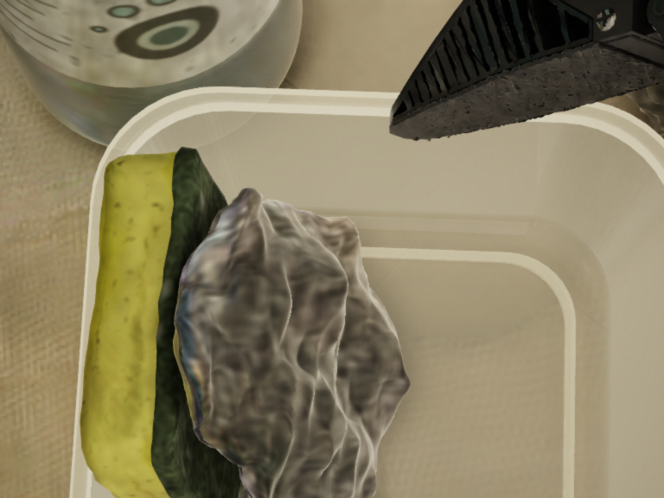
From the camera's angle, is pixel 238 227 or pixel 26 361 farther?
pixel 26 361

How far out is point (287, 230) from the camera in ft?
1.603

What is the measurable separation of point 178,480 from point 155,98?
10.3 centimetres

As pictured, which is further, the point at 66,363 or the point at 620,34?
the point at 66,363

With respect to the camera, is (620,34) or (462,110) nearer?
(620,34)

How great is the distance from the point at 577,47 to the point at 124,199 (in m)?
0.122

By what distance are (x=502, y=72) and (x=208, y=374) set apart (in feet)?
0.300

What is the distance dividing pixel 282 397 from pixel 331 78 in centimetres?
13.3

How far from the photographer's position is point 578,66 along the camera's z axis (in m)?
0.408

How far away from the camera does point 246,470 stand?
1.495 feet

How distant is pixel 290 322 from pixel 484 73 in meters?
0.091

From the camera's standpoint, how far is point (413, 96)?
441 mm

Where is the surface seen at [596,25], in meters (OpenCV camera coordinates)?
(0.052, -0.044, 0.397)

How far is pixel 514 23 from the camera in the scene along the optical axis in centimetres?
41.4

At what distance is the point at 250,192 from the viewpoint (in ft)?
1.522

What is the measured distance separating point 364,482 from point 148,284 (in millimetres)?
91

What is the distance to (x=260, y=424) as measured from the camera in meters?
0.455

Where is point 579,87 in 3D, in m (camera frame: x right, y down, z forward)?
(0.052, -0.034, 0.421)

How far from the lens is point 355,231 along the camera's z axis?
0.527 meters

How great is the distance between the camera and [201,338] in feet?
1.457

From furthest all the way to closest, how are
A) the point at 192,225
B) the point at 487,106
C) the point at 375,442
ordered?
the point at 375,442, the point at 192,225, the point at 487,106

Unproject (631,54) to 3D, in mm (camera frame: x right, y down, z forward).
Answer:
(60, -39, 402)

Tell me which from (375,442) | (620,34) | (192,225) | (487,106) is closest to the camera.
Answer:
(620,34)
